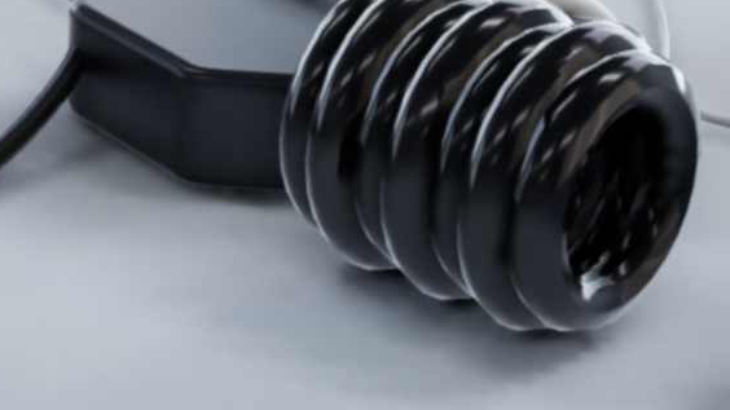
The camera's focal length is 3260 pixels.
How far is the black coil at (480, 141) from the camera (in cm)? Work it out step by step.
Actual span ≈ 7.9 cm
Edge pixels: (296, 68), (684, 223)
Span in pixels = √((684 - 296)² + (223 - 68)²) = 418 px
Depth = focal length · actual span / span in pixels = 3260 · 7.9 / 418 = 61.6 cm
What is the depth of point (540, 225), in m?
0.58
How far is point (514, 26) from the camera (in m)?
0.61
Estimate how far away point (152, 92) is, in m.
0.67
